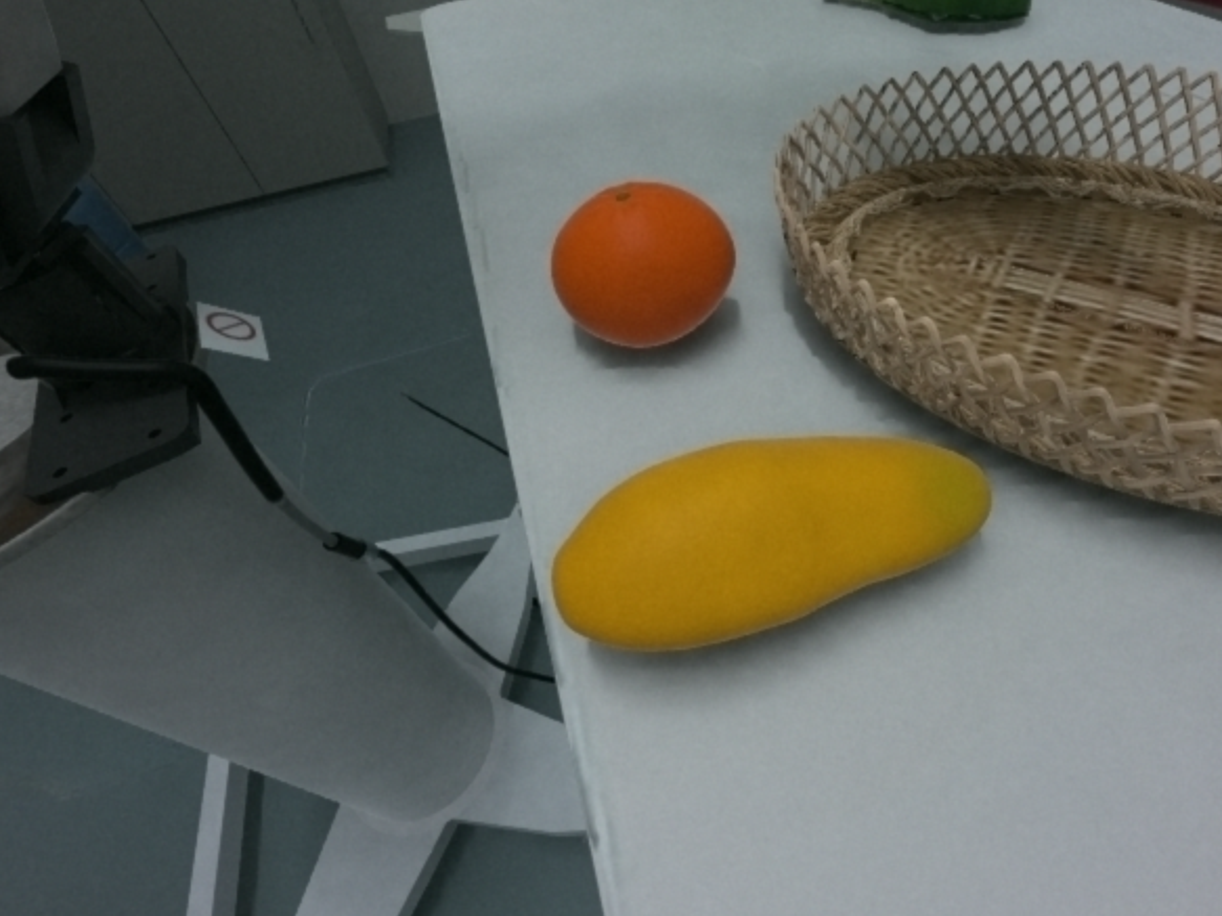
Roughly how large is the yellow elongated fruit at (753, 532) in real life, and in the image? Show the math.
Actual size ≈ 13.3 cm
Edge pixels: (553, 594), (974, 464)
Size in pixels = √((974 − 553)² + (594 − 464)²) = 441 px
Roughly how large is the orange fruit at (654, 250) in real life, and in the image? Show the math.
Actual size ≈ 7.4 cm
Edge pixels: (580, 324), (704, 201)
Size in pixels = √((704 − 580)² + (324 − 201)²) = 175 px
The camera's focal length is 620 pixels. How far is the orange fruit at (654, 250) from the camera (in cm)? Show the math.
Distance from the camera = focal length × actual size / size in pixels = 620 × 7.4 / 175 = 26.2 cm
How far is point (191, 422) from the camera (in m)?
0.30
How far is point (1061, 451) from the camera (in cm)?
20.3
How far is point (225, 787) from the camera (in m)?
0.81
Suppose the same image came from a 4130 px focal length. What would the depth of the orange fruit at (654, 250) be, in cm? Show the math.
Distance from the camera = focal length × actual size / size in pixels = 4130 × 7.4 / 175 = 174.6 cm
